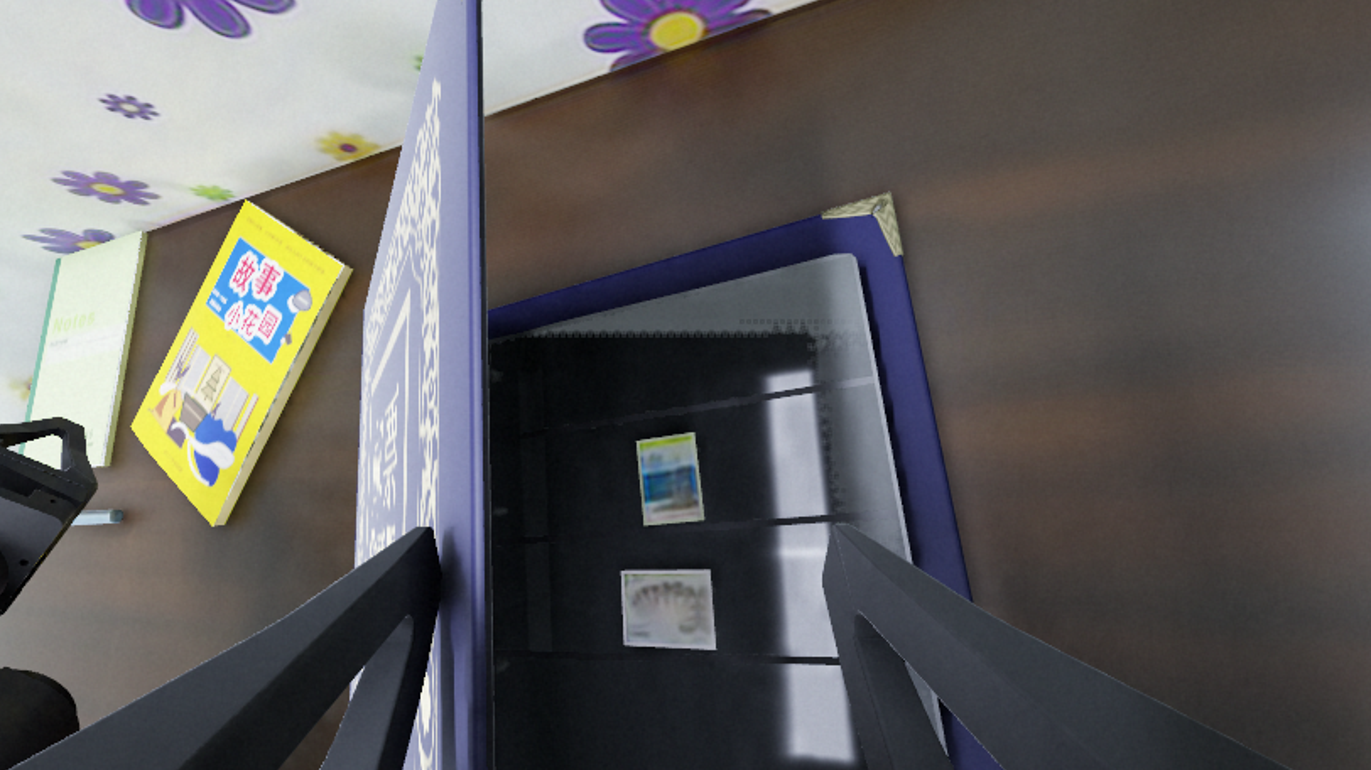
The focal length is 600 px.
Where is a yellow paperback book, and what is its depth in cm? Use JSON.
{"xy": [232, 318], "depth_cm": 45.4}
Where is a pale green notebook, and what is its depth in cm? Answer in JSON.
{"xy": [65, 374], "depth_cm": 55.9}
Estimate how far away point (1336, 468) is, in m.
0.197
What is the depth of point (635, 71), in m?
0.351
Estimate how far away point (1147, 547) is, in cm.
21.3
